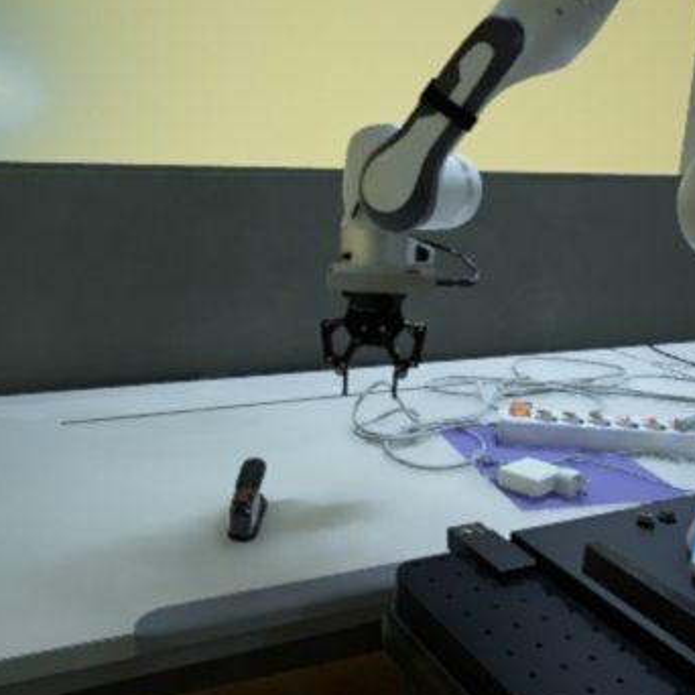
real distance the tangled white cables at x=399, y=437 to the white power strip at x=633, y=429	0.36 metres
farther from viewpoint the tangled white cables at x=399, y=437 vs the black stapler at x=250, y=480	the tangled white cables
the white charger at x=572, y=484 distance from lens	1.11 metres
